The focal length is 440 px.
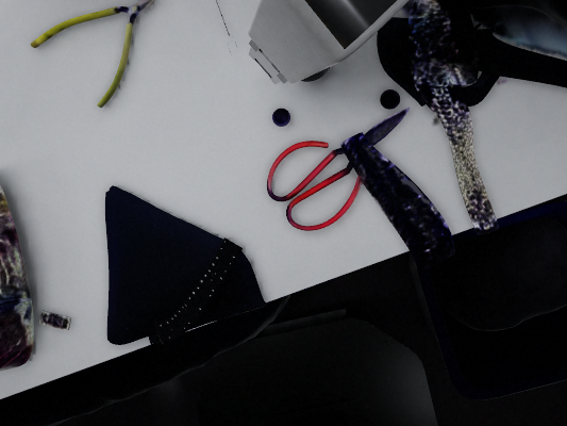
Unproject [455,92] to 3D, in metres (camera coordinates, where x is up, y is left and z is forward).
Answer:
(0.135, -0.193, 0.491)

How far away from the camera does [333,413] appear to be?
95.9 centimetres

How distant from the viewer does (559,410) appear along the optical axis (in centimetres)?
119.6

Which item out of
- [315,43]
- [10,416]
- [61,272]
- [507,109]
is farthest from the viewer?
[10,416]

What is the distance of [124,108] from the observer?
20.62 inches

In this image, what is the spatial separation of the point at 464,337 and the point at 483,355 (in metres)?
0.13

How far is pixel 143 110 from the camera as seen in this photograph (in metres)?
0.52

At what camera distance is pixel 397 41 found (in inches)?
19.62

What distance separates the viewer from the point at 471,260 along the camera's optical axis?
0.94 metres

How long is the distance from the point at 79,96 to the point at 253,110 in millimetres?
212

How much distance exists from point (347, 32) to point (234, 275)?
14.94 inches

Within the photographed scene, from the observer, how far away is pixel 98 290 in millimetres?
519

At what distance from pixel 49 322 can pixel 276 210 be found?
297mm

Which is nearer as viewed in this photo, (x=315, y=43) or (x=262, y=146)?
(x=315, y=43)

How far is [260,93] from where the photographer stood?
512 millimetres

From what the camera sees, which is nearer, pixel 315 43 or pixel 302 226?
pixel 315 43

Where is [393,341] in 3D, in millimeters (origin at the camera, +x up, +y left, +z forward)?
(-284, -243, 975)
